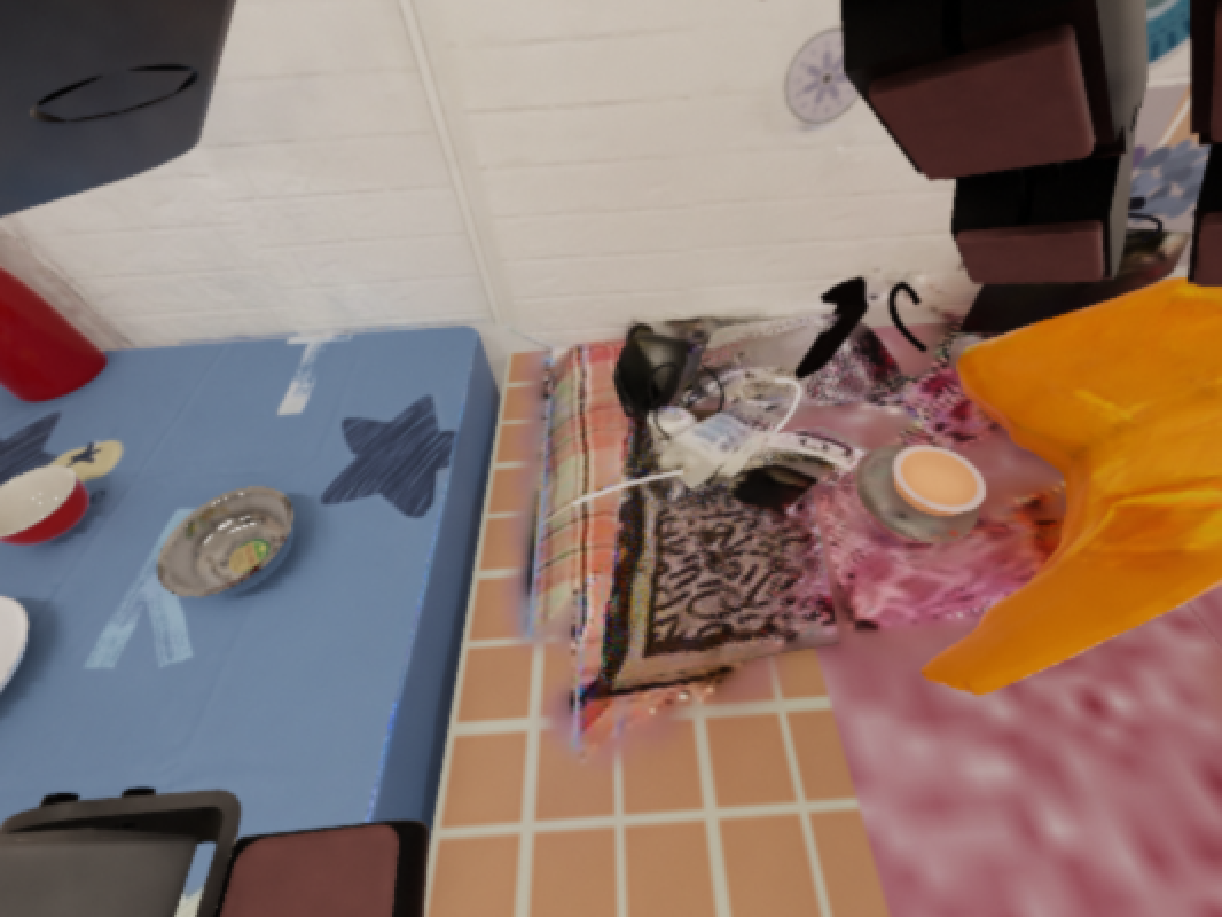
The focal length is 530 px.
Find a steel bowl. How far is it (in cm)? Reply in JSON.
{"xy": [189, 565], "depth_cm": 60.8}
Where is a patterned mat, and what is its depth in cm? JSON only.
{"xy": [760, 592], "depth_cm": 65.3}
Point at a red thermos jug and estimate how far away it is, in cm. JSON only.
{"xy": [12, 319], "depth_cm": 76.2}
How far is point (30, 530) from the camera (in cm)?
61.7
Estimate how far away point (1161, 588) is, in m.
0.48
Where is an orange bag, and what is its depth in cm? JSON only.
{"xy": [1207, 457], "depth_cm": 58.3}
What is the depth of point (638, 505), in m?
0.75
